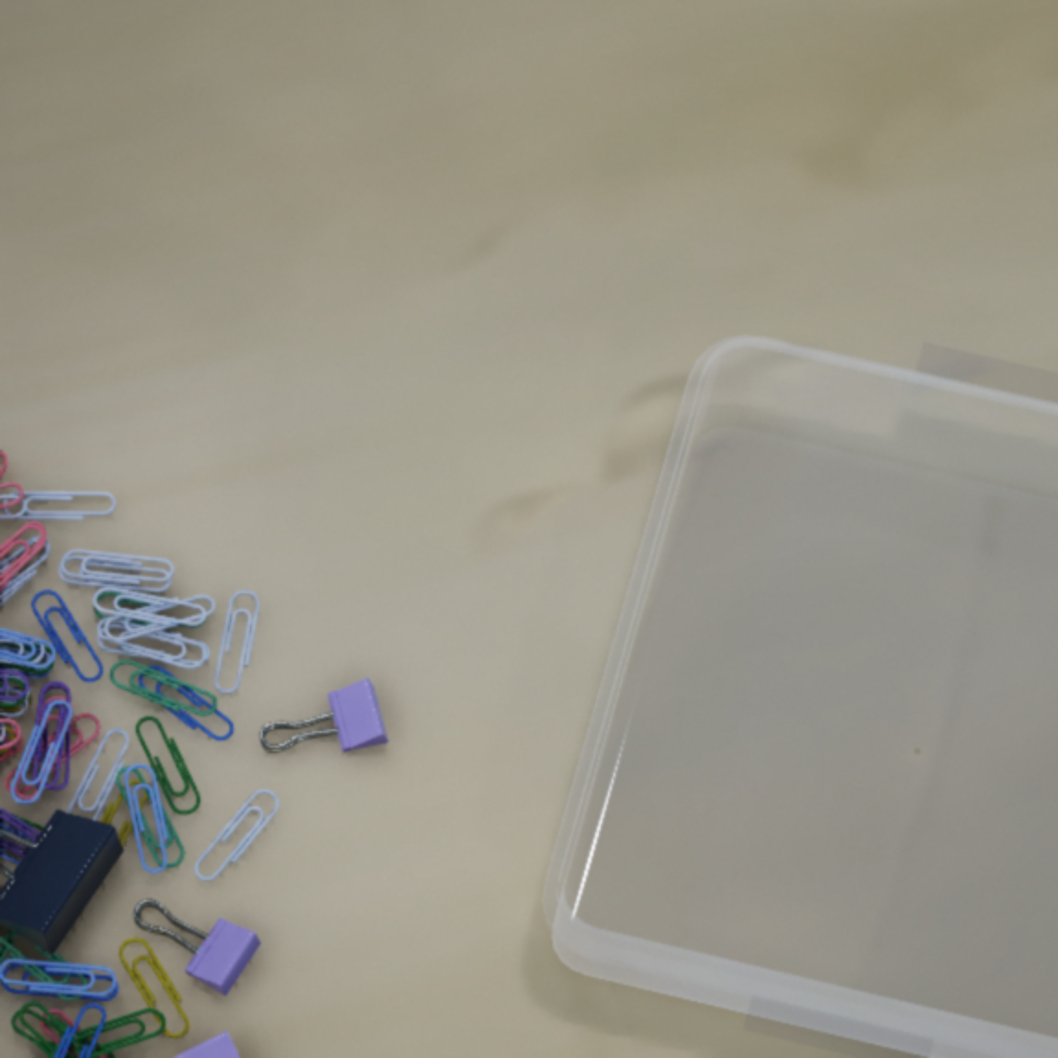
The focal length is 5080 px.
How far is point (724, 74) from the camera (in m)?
1.348
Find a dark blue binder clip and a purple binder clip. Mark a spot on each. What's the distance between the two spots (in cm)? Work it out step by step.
Dark blue binder clip: pixel (63, 847), depth ≈ 123.4 cm
Purple binder clip: pixel (225, 937), depth ≈ 123.3 cm
Offset in the image plane ≈ 4.5 cm
Depth offset = 123.4 - 123.3 = 0.1 cm
Straight-line distance = √(offset in the image plane² + depth offset²) = √(4.5² + 0.1²) = 4.5 cm
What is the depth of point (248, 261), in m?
1.321
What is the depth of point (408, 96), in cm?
134.4
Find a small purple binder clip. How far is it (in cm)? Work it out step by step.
Pixel: (346, 702)
Opposite edges: (260, 741), (379, 709)
Size in pixels = √((379 - 260)² + (741 - 709)²) = 123 px
Actual size ≈ 3.0 cm
Depth = focal length × actual size / size in pixels = 5080 × 3.0 / 123 = 123.9 cm
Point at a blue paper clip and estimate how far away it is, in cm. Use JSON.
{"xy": [74, 989], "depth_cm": 122.5}
